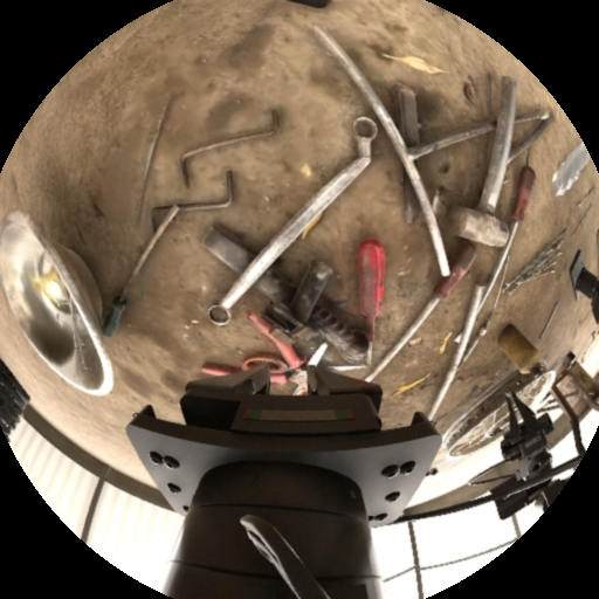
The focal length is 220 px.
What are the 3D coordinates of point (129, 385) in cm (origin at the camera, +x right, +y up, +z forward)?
(-38.6, -19.5, 37.8)

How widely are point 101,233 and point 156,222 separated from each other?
10.6cm

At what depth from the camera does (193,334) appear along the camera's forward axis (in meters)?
0.297

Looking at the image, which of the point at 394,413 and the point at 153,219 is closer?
the point at 153,219

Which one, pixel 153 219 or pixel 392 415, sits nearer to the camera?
pixel 153 219

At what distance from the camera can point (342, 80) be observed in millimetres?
146

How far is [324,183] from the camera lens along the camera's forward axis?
205mm

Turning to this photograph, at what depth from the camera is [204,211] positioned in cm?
21.4

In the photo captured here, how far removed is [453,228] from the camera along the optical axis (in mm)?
208

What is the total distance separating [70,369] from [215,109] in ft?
1.589

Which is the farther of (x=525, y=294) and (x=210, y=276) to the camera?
(x=525, y=294)

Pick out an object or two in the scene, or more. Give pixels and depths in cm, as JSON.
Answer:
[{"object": "ring spanner", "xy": [331, 186], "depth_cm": 19.0}, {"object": "red handled screwdriver", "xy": [523, 195], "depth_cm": 17.3}]

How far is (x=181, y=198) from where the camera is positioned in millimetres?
204

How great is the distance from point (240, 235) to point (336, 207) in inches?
4.20

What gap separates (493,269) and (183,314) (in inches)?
18.28

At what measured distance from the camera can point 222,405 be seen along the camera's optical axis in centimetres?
6.9

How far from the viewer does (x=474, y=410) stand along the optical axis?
14.88 inches

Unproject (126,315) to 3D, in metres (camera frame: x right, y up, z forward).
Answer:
(-0.274, -0.025, 0.281)
